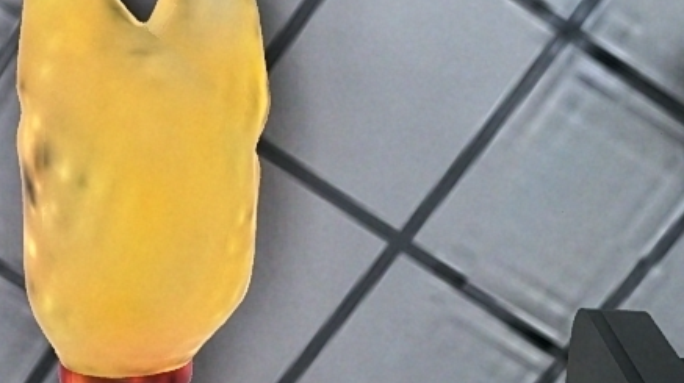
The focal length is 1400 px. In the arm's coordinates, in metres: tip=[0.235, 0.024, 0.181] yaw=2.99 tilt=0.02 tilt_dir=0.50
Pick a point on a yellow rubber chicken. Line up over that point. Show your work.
Yellow rubber chicken: pixel (157, 133)
Going straight down, the gripper lands at: (263, 127)
Offset right in the image ≈ -0.016 m
Offset up in the image ≈ 0.008 m
Image right, in the arm's axes = (cos(yaw), sin(yaw)) = (cos(2.99), sin(2.99)) = (-0.989, 0.151)
Image up, in the arm's axes = (-sin(yaw), cos(yaw)) = (-0.151, -0.989)
Move = offset right · image right + offset up · image up = -0.016 · (-0.989, 0.151) + 0.008 · (-0.151, -0.989) = (0.015, -0.010) m
New position = tip + move = (0.235, 0.024) + (0.015, -0.010) = (0.250, 0.014) m
Length of the move = √(0.015² + (-0.010)²) = 0.018 m
Lined up before moving (within 0.02 m)? 0.018 < 0.02, so yes
